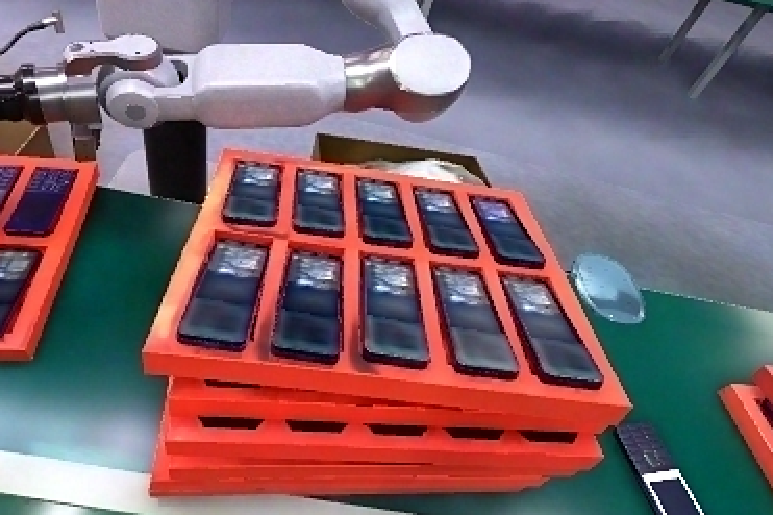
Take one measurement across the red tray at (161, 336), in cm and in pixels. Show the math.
Physical span ≈ 37.8 cm
Opposite edges: (179, 260), (579, 304)
Apparent span = sqrt((579 - 179)^2 + (304 - 260)^2) = 402 px
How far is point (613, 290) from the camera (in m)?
0.75
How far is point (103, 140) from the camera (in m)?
1.81
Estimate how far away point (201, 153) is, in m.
1.04
